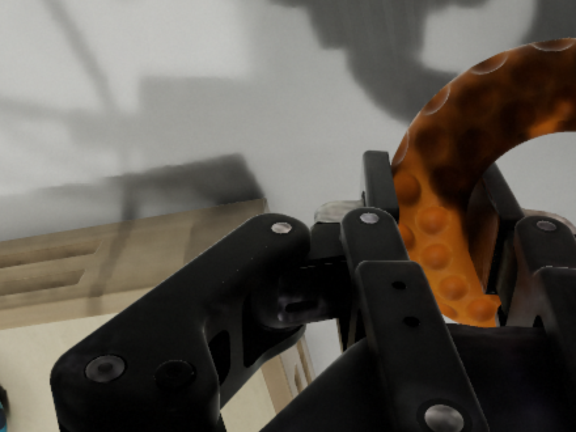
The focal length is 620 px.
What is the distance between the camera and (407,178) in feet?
0.52

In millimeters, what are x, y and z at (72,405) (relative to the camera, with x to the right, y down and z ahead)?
(-29, 26, 87)

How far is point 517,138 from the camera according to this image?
14.5 cm

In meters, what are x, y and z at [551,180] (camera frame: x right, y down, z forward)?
(0.109, -0.015, 0.248)

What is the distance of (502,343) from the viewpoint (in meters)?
0.10

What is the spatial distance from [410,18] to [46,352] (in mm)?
231

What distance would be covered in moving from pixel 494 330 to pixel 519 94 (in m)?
0.06

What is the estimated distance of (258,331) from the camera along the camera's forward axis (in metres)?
0.13

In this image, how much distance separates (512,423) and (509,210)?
65 mm

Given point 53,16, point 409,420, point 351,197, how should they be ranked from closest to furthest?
point 409,420, point 53,16, point 351,197

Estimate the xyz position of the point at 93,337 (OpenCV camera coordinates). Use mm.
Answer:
(-29, 18, 96)

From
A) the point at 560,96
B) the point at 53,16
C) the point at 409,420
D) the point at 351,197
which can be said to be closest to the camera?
the point at 409,420

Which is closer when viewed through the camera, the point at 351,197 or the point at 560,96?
the point at 560,96

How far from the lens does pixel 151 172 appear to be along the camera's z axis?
257 millimetres

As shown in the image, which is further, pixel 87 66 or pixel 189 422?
pixel 87 66

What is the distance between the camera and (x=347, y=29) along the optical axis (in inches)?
8.73

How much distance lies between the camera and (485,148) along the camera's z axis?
14.7 cm

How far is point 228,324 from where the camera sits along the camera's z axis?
11.0cm

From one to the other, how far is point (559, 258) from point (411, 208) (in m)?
0.05

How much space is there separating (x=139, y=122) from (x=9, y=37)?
0.05 metres

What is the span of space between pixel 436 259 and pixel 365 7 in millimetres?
102

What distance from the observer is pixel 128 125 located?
246 millimetres
